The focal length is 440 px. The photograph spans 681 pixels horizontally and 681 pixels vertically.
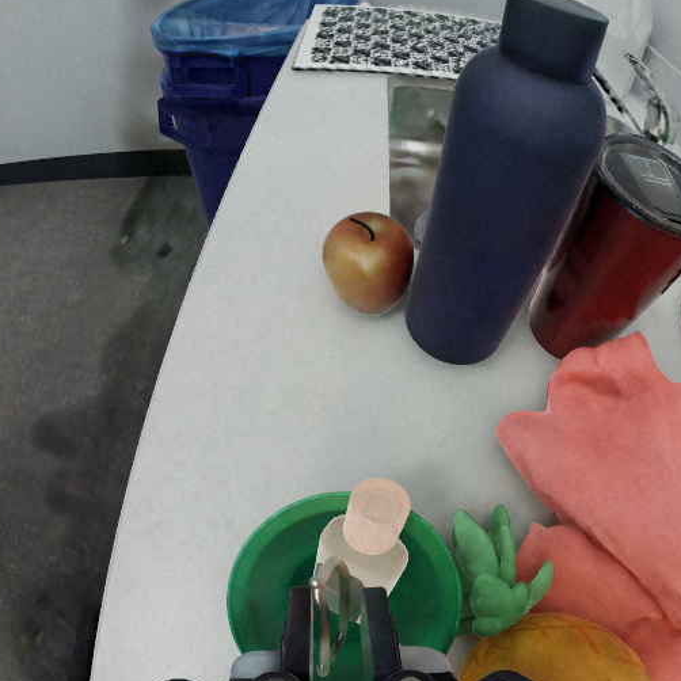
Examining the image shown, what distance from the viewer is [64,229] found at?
1.572 m

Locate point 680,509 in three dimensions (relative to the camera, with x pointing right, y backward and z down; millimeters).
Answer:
(160, -152, 83)

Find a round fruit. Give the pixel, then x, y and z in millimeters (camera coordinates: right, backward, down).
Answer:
(365, 262), at (16, -265, -48)

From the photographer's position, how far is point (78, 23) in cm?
109.9

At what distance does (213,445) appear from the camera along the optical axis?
25.3 cm

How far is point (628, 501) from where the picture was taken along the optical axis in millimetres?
165

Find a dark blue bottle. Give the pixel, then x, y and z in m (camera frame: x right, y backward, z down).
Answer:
[484,236], at (0.067, -0.190, -0.047)

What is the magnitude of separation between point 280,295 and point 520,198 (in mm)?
194

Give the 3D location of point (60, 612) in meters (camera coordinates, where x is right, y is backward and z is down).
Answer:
(-0.729, -0.836, 0.744)

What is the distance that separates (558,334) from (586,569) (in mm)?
155

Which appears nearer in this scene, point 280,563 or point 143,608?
point 280,563

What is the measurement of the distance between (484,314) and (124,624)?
0.271m

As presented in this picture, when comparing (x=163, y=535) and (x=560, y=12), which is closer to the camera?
(x=560, y=12)

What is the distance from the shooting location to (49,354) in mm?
1251

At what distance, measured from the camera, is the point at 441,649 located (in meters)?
0.119

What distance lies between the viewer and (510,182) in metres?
0.161

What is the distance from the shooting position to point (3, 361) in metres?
1.225

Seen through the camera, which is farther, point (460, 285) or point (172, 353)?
point (172, 353)

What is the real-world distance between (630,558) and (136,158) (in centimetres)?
204.1
